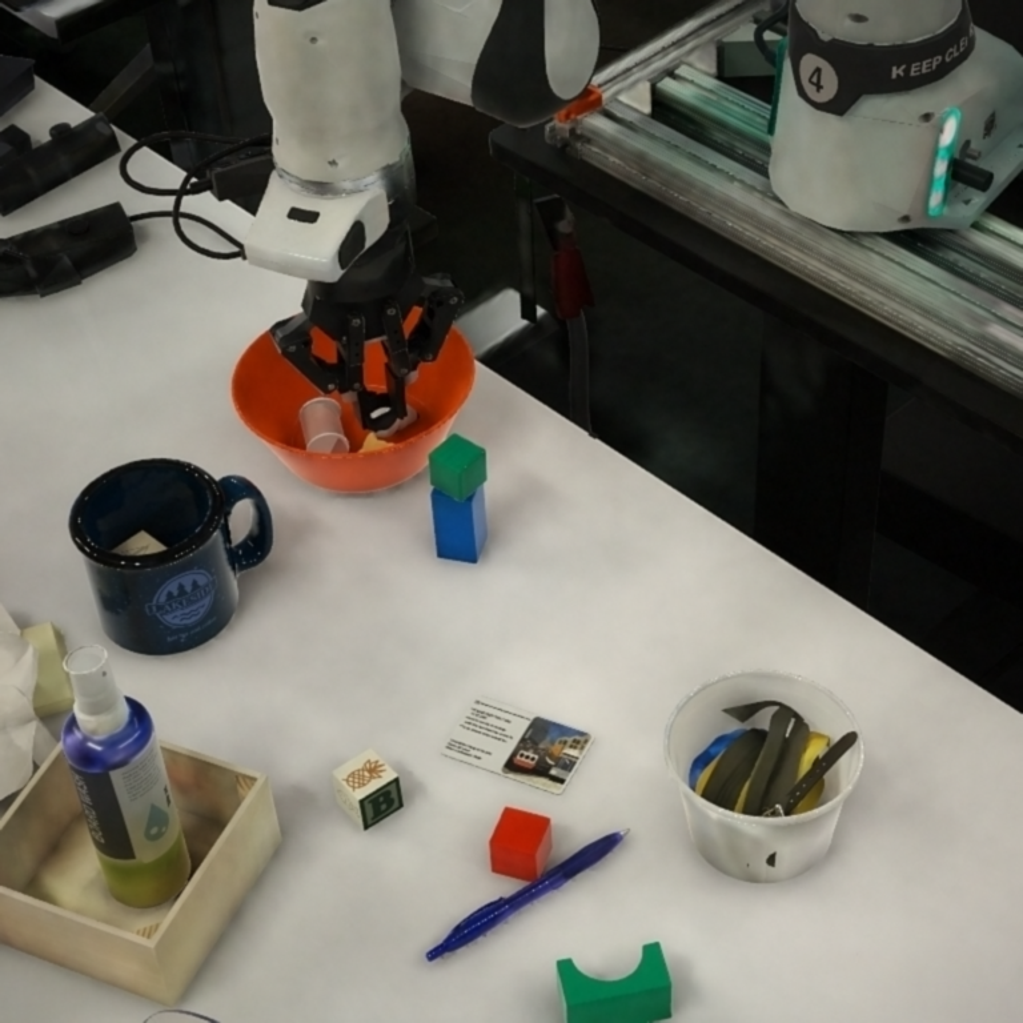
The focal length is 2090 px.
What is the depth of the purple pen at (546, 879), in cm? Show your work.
Physical span ≈ 14.9 cm
Edges: (426, 956), (629, 828)
Span in the image = √((629 − 426)² + (956 − 828)²) = 240 px
Depth = focal length × physical span / span in the image = 2090 × 14.9 / 240 = 129.8 cm
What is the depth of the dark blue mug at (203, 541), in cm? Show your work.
Physical span ≈ 13.3 cm
Edges: (88, 580), (272, 518)
Span in the image = √((272 − 88)² + (580 − 518)²) = 194 px
Depth = focal length × physical span / span in the image = 2090 × 13.3 / 194 = 143.3 cm
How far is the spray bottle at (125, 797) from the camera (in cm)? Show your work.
Physical span ≈ 5.1 cm
Edges: (82, 809), (170, 786)
Span in the image = √((170 − 82)² + (809 − 786)²) = 91 px
Depth = focal length × physical span / span in the image = 2090 × 5.1 / 91 = 117.1 cm
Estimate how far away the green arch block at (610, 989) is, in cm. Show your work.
Physical span ≈ 6.3 cm
Edges: (559, 999), (669, 979)
Span in the image = √((669 − 559)² + (999 − 979)²) = 112 px
Depth = focal length × physical span / span in the image = 2090 × 6.3 / 112 = 117.6 cm
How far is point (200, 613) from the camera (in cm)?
138.9
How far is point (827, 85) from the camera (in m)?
1.40
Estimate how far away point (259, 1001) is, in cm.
120.2
